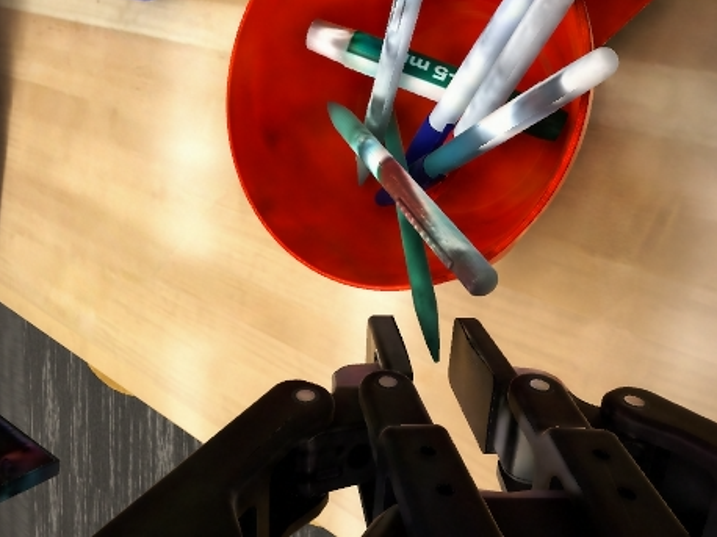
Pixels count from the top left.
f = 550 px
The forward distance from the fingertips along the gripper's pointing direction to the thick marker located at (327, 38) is ten centimetres.
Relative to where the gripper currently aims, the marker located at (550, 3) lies three centimetres right and ten centimetres up.
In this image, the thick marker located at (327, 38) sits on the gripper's left.
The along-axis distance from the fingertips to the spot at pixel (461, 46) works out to twelve centimetres.
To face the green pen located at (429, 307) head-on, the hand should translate zero centimetres right and one centimetre up.
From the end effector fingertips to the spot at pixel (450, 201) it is eleven centimetres.
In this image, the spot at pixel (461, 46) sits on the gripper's right.
